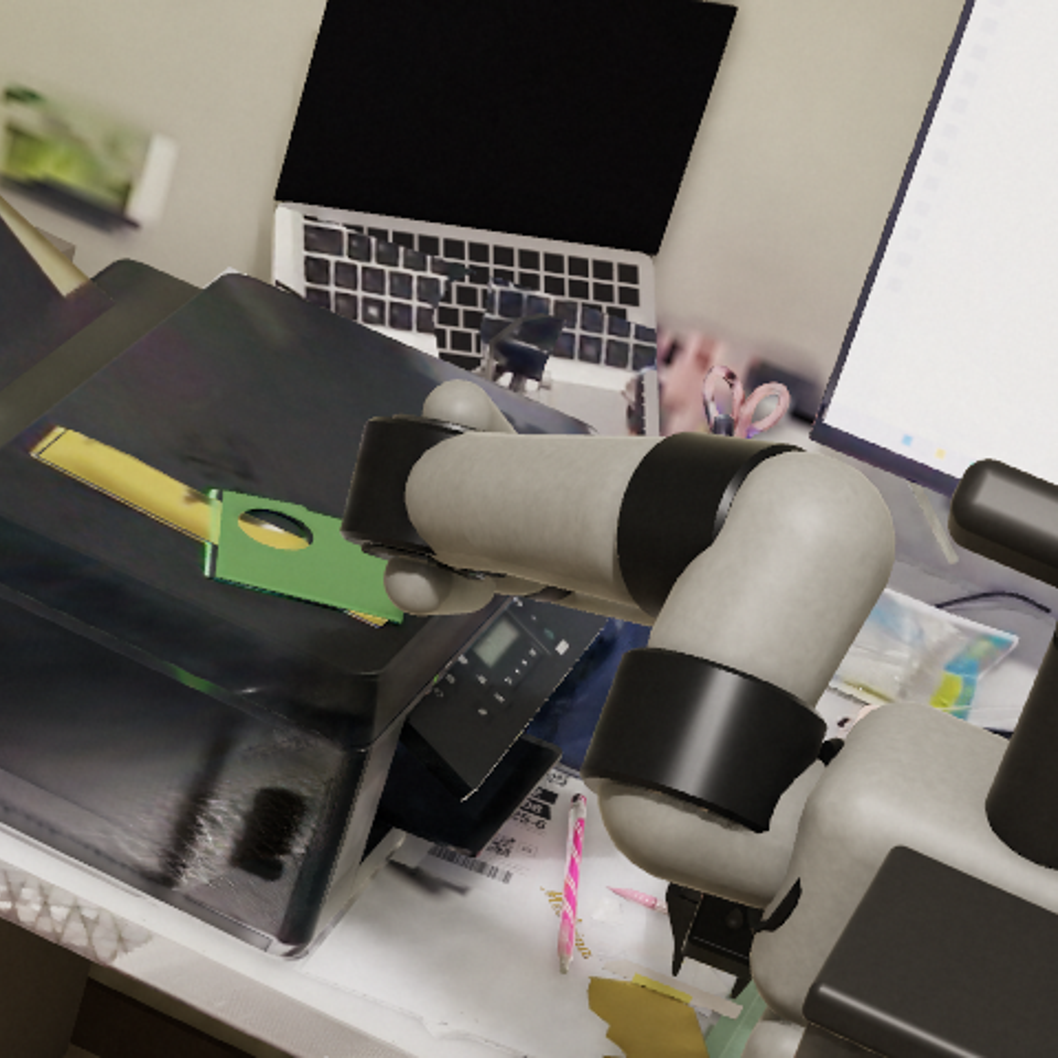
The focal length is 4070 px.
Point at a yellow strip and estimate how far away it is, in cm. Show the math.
Position in the image: (135, 486)
Endpoints: (55, 440), (220, 523)
Size in the image = sqrt((220 - 55)**2 + (523 - 440)**2) = 185 px
Real size ~ 11.4 cm
Depth = focal length * real size / size in the image = 4070 * 11.4 / 185 = 250.8 cm
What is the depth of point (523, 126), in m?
2.87
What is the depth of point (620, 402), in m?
2.88
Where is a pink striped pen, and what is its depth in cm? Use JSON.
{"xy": [569, 920], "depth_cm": 244.8}
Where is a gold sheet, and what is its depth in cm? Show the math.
Position in the image: (627, 1008)
Endpoints: (599, 1016), (702, 1033)
Size in the image = sqrt((702 - 599)**2 + (1033 - 1016)**2) = 104 px
Real size ~ 6.3 cm
Depth = focal length * real size / size in the image = 4070 * 6.3 / 104 = 246.5 cm
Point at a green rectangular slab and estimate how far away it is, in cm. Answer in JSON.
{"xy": [344, 585], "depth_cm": 234.1}
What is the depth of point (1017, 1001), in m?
1.62
